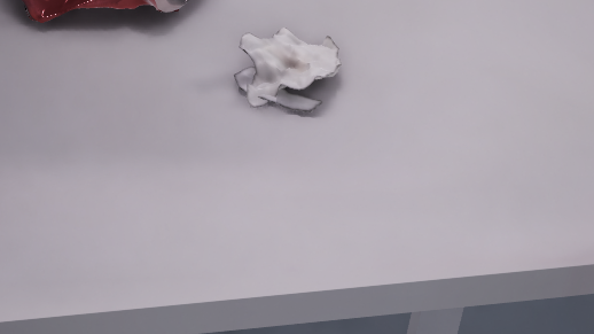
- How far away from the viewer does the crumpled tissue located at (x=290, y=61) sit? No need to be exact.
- roughly 5 feet
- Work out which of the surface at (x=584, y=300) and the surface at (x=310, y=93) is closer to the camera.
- the surface at (x=310, y=93)
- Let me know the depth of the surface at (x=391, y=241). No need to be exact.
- roughly 4 feet
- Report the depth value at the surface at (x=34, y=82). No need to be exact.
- roughly 4 feet
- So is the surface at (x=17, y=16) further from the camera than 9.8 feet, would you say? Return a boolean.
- false
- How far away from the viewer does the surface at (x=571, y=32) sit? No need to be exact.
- roughly 5 feet
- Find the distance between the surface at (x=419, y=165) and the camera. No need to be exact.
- roughly 4 feet
